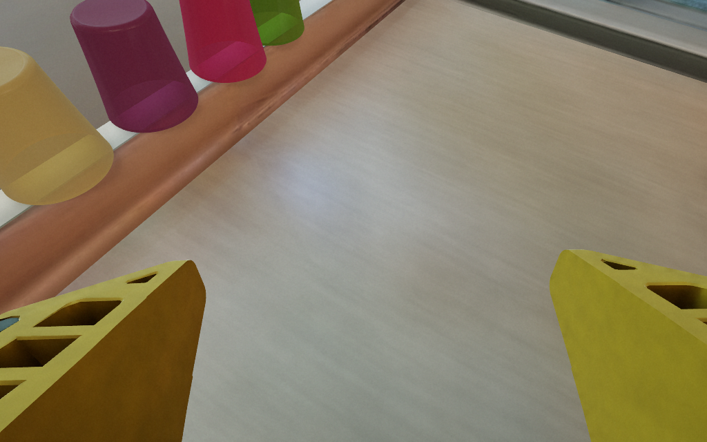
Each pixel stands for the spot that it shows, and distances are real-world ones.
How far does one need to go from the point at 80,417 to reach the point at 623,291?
0.094 metres

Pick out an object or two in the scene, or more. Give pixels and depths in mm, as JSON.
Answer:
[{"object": "purple plastic cup", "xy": [147, 58], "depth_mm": 279}, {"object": "magenta plastic cup", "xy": [238, 56], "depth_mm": 349}]

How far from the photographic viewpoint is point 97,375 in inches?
2.27

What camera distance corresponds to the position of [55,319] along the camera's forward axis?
0.068m

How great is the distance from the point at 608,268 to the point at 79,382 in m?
0.098

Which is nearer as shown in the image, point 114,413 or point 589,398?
point 114,413

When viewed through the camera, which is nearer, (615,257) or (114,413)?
(114,413)

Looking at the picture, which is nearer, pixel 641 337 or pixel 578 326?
pixel 641 337

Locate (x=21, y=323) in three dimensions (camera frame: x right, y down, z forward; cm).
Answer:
(-5.9, 1.8, 6.5)

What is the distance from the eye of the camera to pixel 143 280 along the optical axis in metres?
0.083

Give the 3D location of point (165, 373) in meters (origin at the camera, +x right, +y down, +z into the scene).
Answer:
(-0.040, 0.032, 0.078)

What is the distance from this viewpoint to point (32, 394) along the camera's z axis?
1.88 inches

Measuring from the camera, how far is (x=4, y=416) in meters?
0.044

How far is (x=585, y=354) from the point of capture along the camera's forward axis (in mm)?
83

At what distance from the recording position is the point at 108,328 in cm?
6.2

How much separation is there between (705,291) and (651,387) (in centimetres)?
2.2

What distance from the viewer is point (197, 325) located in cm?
9.4

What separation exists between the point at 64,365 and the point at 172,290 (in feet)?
0.099
